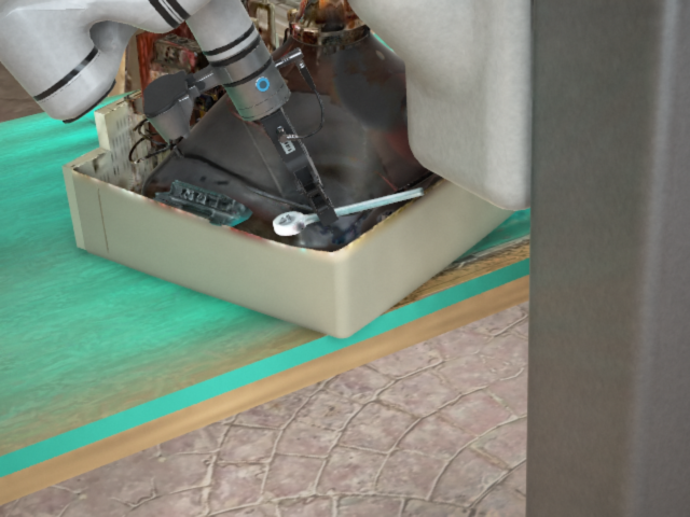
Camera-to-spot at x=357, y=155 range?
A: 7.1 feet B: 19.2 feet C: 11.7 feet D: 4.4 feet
D
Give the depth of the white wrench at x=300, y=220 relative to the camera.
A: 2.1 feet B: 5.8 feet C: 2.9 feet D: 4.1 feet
D
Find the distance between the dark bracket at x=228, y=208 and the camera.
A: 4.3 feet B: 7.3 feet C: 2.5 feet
A
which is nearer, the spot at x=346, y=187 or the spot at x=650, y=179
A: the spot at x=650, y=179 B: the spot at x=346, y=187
A
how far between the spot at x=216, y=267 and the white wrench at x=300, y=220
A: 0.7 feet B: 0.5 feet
B
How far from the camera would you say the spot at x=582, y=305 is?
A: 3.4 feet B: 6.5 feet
A
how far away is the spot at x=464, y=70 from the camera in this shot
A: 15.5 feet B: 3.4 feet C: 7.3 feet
B
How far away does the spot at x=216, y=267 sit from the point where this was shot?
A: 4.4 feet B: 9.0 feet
A
